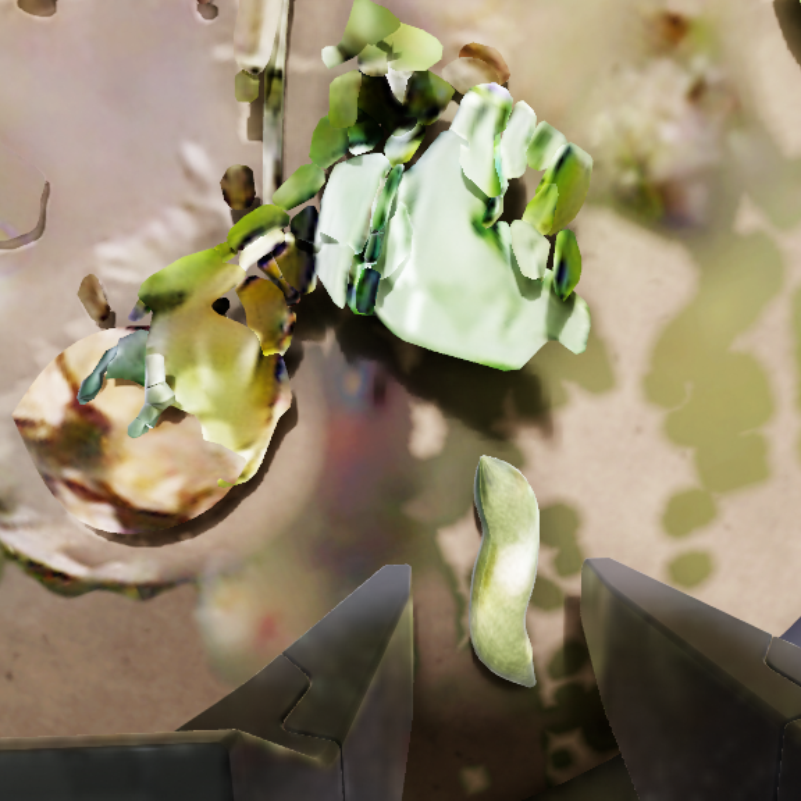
**To pick up the green pod seen at 513,561, how wide is it across (cm)?**
1.0

**camera to the brown leaf seen at 98,474 distance pls
Report lengths in cm.**
10.6

